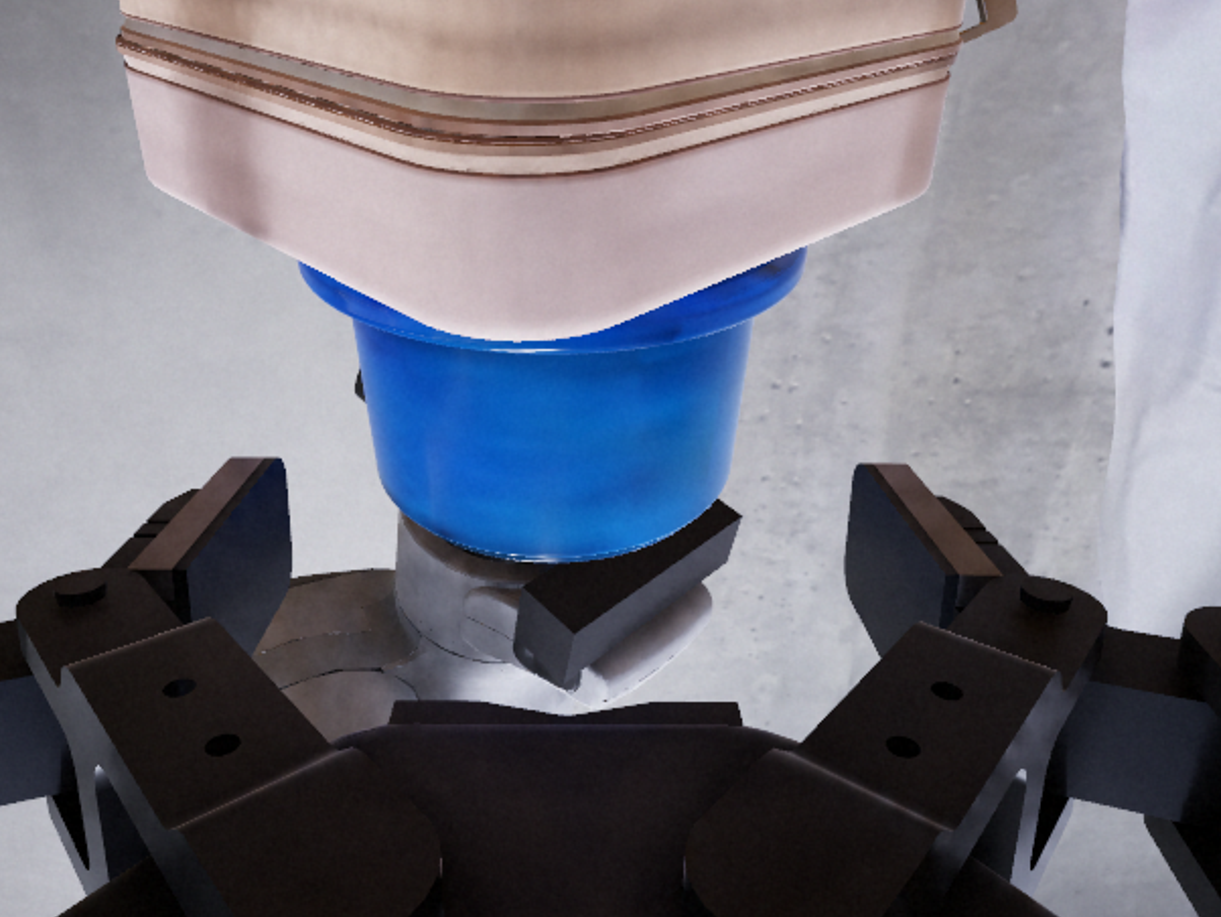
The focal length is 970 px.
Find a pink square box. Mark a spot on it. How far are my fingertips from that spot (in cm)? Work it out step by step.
Where the fingertips would meet: pixel (570, 503), depth ≈ 15.3 cm
Pink square box: pixel (337, 53), depth ≈ 10.1 cm
Forward = object depth − fingertip depth = 10.1 − 15.3 = -5.2 cm
Right of the fingertips ≈ -2.3 cm
Down from the fingertips ≈ -5.4 cm
Distance = √(forward² + right² + down²) = √((-5.2)² + (-2.3)² + (-5.4)²) = 7.8 cm
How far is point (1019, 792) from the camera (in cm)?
8.1
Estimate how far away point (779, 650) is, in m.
1.025
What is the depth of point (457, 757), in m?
0.078
